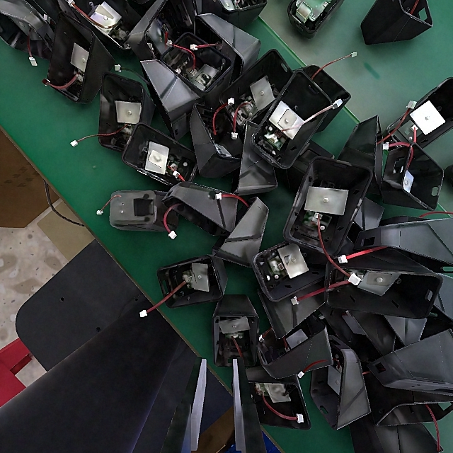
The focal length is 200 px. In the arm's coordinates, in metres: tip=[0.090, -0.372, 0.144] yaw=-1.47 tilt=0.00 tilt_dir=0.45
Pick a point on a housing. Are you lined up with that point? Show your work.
Housing: pixel (232, 318)
Going straight down, the gripper lands at: (221, 333)
Error right in the picture ≈ 0.011 m
Error up in the picture ≈ 0.022 m
Picture right, in the arm's axes = (cos(yaw), sin(yaw)) = (cos(-1.47), sin(-1.47)) = (0.101, -0.995)
Picture up, in the arm's axes = (-sin(yaw), cos(yaw)) = (0.995, 0.101)
Move = error right × picture right + error up × picture up = 0.011 × (0.101, -0.995) + 0.022 × (0.995, 0.101) = (0.023, -0.009) m
New position = tip + move = (0.090, -0.372) + (0.023, -0.009) = (0.113, -0.381) m
Distance to move = √(0.023² + (-0.009)²) = 0.025 m
Lined up (within 0.02 m)? 0.025 ≥ 0.02, so no
